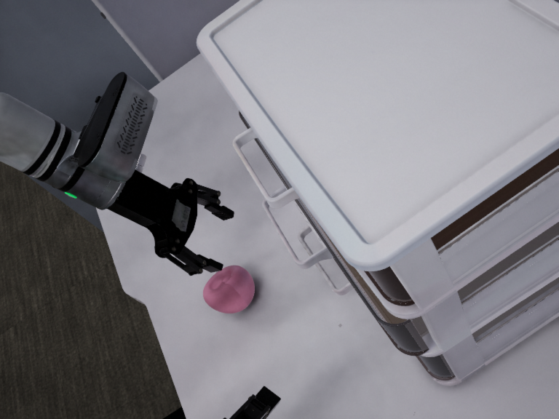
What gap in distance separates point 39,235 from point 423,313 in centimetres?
199.2

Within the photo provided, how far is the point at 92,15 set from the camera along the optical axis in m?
0.97

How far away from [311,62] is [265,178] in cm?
36.2

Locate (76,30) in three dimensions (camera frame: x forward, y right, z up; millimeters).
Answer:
(994, -342, 302)

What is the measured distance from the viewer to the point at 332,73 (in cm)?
49.7

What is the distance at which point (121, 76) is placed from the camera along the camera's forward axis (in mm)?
517

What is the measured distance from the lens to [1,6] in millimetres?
944

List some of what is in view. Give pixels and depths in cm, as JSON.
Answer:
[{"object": "pink peach", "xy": [228, 292], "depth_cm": 72.4}]

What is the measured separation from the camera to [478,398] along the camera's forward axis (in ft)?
1.96

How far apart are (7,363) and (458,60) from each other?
1894 millimetres

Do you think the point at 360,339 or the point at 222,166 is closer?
the point at 360,339

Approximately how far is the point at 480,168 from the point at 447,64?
0.10 m

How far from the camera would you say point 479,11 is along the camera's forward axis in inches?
18.31

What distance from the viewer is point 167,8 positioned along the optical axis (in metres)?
1.01

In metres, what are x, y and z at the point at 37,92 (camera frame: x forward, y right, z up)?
(1.094, -0.450, 0.218)

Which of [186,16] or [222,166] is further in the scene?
[186,16]

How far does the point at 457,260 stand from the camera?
42.7cm

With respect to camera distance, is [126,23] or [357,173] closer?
[357,173]
